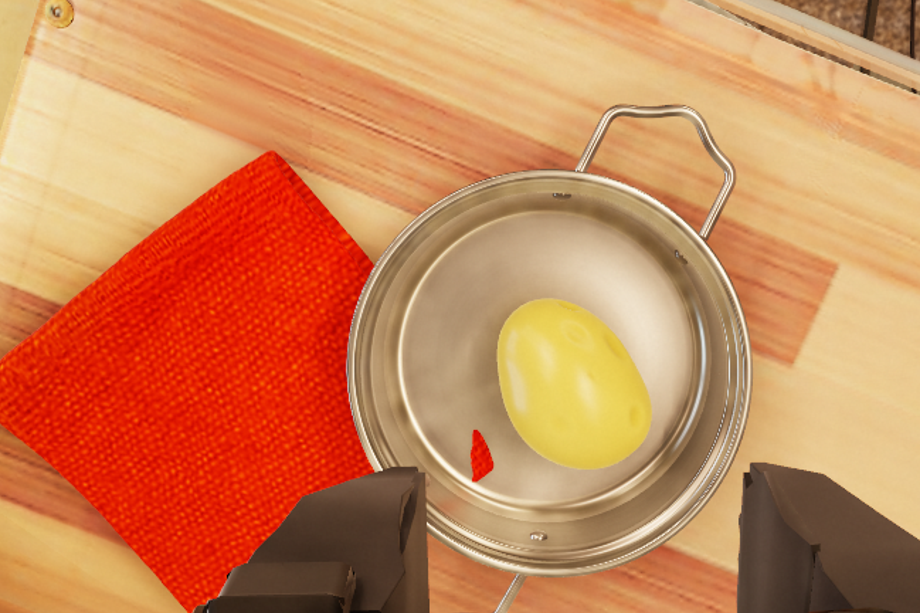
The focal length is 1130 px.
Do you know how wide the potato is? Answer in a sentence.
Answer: The potato has a width of 3.3 centimeters.
